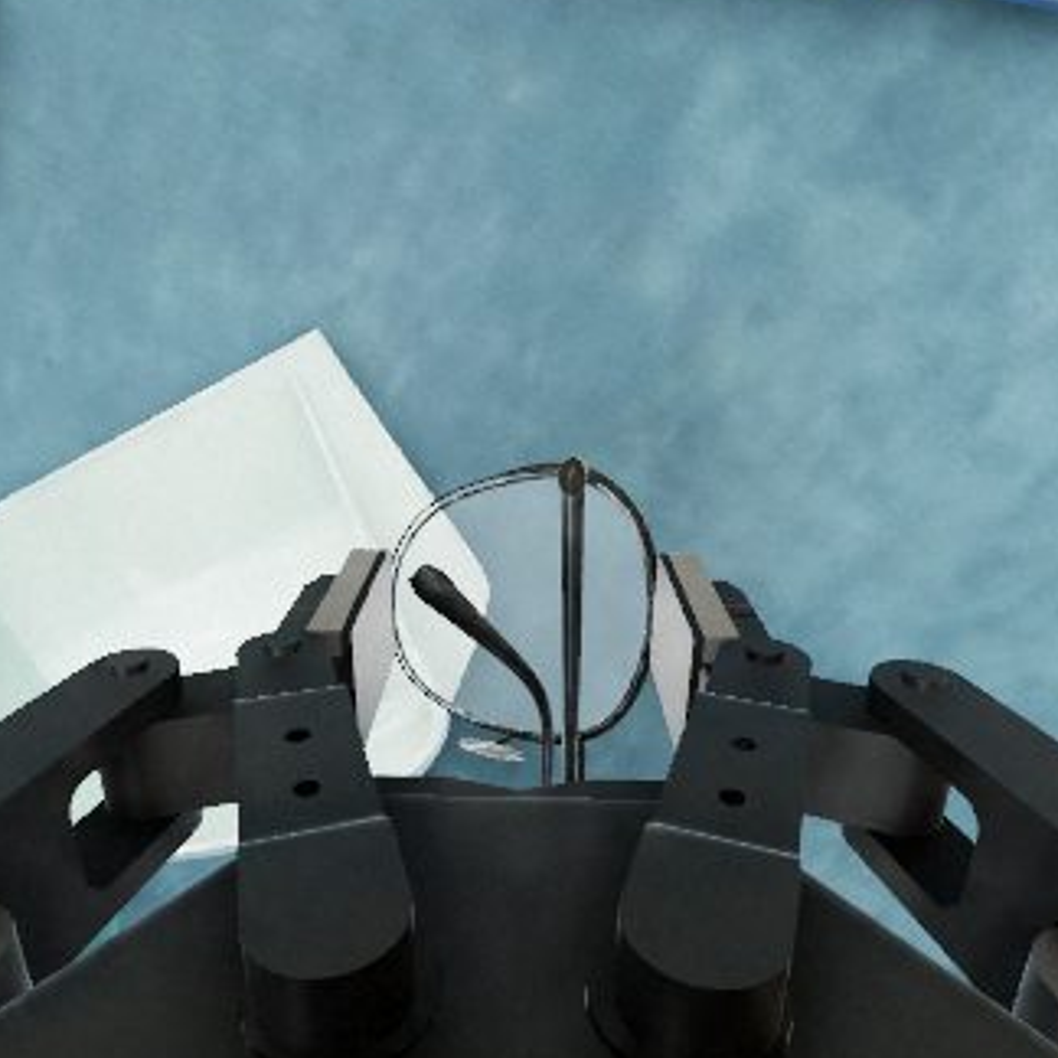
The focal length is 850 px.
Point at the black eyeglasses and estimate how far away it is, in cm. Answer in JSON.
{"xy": [484, 569], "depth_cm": 15.6}
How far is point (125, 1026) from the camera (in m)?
0.060
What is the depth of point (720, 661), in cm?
11.0
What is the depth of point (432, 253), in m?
0.225
